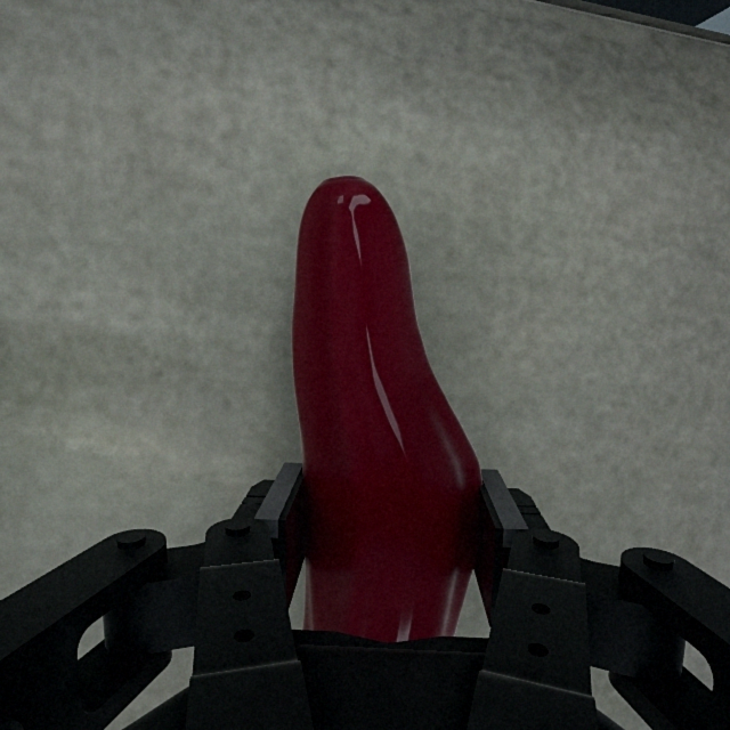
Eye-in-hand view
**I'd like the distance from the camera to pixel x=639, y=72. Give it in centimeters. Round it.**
19

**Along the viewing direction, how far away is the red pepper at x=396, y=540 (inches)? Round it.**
5

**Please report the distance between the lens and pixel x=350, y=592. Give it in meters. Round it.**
0.13

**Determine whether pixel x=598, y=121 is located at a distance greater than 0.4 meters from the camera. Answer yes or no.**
no

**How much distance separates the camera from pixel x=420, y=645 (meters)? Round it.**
0.08

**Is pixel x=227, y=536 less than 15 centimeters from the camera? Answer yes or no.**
yes

